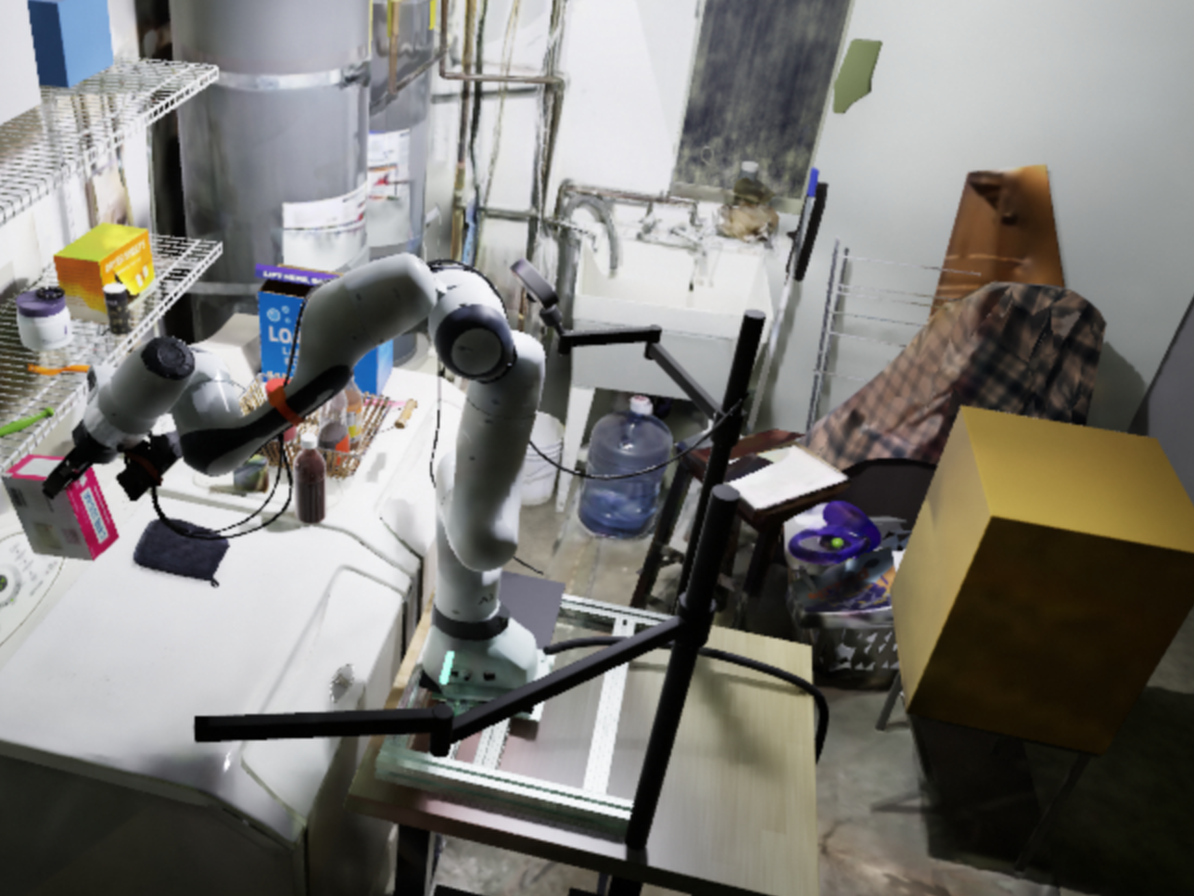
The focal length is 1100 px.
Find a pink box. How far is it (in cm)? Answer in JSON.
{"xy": [84, 533], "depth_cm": 167.3}
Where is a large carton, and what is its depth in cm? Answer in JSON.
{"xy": [1079, 548], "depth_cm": 220.1}
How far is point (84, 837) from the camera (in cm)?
177.7
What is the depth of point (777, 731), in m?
1.935
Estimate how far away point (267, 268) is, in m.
2.462
